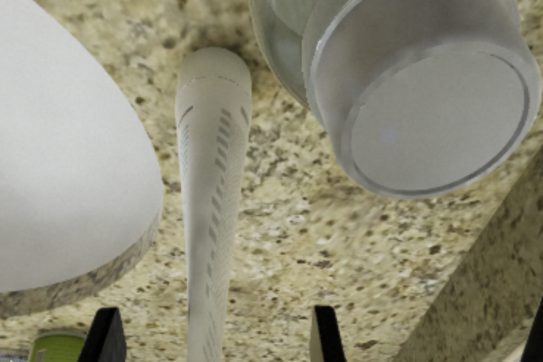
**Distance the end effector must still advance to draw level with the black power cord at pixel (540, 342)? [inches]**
I'd say 0.3 in.

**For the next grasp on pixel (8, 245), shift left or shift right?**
Left!

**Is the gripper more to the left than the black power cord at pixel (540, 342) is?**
Yes

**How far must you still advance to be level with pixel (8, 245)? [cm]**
It's 28.2 cm.

